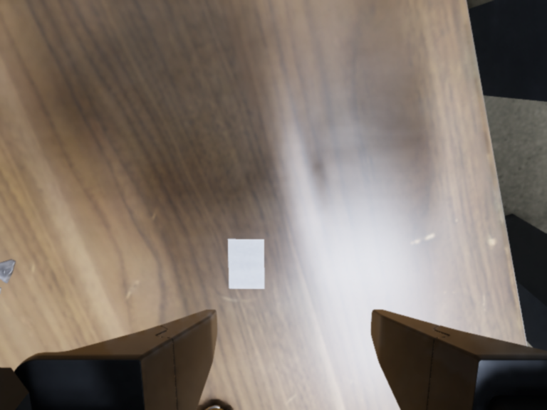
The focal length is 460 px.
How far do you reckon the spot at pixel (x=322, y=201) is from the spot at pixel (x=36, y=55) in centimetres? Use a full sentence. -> The vector from the spot at pixel (x=322, y=201) to the spot at pixel (x=36, y=55) has a length of 15.4 centimetres.
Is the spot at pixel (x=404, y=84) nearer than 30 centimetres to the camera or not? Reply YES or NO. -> YES
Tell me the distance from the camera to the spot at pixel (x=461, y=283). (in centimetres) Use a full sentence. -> In camera coordinates, the spot at pixel (x=461, y=283) has a depth of 24.6 centimetres.
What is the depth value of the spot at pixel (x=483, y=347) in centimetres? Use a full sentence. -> The camera is separated from the spot at pixel (x=483, y=347) by 10.8 centimetres.
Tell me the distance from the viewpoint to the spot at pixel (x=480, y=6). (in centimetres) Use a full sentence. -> The spot at pixel (x=480, y=6) is at a depth of 68.3 centimetres.
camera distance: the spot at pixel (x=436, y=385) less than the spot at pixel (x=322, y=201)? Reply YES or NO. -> YES
